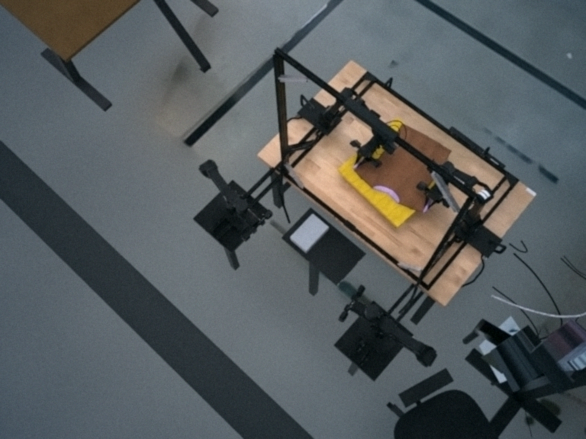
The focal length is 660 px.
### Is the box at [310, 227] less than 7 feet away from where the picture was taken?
no

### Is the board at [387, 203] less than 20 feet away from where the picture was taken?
yes

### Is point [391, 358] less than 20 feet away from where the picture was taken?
yes

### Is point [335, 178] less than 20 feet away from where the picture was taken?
yes

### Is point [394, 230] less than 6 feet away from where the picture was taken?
no

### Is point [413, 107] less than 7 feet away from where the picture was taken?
no

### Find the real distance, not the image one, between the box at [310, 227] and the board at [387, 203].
The board at [387, 203] lies at a distance from the box at [310, 227] of about 1.3 feet.

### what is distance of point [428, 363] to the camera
In camera coordinates, point [428, 363] has a depth of 9.5 feet.

